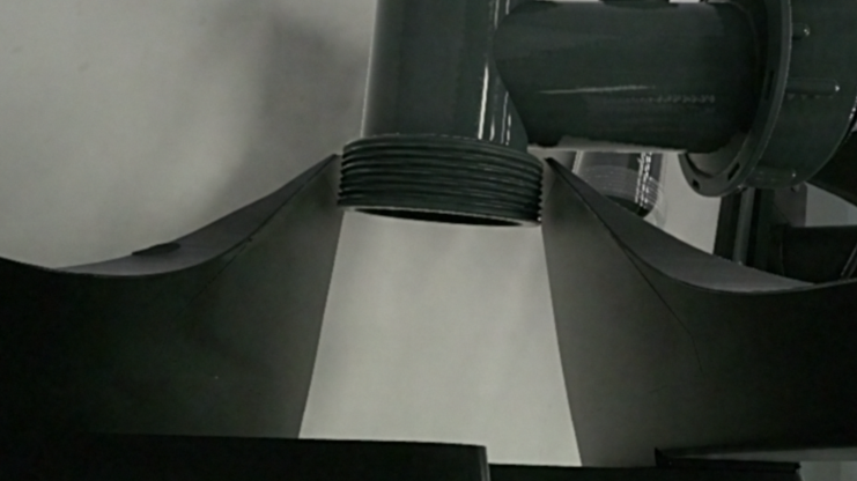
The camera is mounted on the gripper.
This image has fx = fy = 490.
Sighting down the gripper, is the union nut at column 797, row 12 within 4 cm of that line? Reply YES or NO. -> NO
Please report the distance between the lens and the union nut at column 797, row 12. Reply in plain English. -> From the viewpoint of this photo, the union nut at column 797, row 12 is 11.3 cm away.
